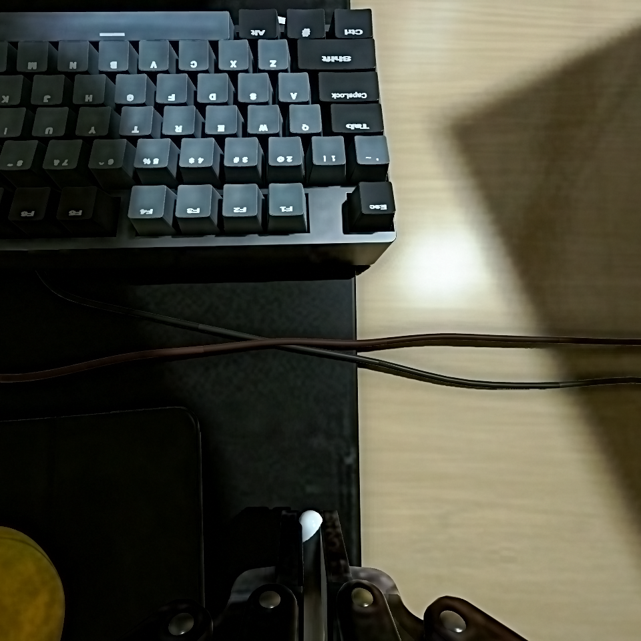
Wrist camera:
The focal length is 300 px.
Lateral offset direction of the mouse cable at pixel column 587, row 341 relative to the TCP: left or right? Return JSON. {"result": "right"}
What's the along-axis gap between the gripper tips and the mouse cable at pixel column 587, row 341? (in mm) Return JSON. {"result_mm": 37}
